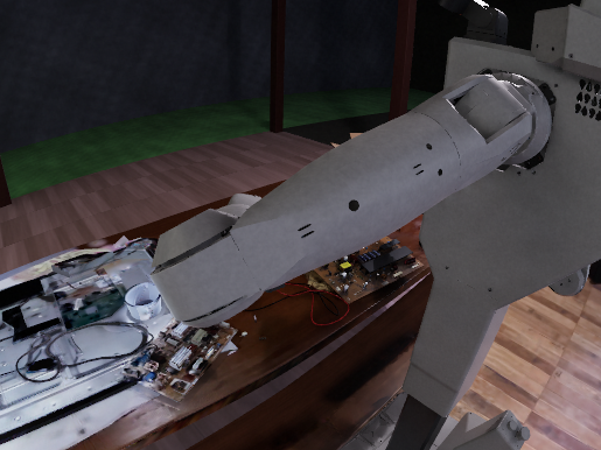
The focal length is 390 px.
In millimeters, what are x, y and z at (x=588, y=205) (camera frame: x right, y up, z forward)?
(473, 38, 517)

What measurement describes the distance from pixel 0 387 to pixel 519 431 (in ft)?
4.187

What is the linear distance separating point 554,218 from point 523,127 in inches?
8.74

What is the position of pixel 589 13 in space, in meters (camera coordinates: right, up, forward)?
(0.412, 0.309, 0.390)

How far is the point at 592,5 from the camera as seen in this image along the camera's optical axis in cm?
42.5

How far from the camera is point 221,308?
358mm

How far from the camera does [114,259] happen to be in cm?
113.1

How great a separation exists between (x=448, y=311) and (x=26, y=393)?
95.4cm

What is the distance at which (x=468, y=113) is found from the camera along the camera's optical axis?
466 mm

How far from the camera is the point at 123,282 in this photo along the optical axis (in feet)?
3.371

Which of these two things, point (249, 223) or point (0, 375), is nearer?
point (249, 223)

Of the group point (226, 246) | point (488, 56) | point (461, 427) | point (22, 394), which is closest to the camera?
point (226, 246)

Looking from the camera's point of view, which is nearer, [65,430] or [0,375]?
[65,430]

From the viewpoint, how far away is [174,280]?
0.346 meters

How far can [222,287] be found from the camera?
1.137ft

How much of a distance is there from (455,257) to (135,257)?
36.53 inches

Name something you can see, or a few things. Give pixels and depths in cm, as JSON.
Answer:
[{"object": "green circuit board", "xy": [99, 303], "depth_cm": 92.8}, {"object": "white cup", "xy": [135, 310], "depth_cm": 87.3}]

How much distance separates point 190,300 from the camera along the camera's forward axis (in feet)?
1.140
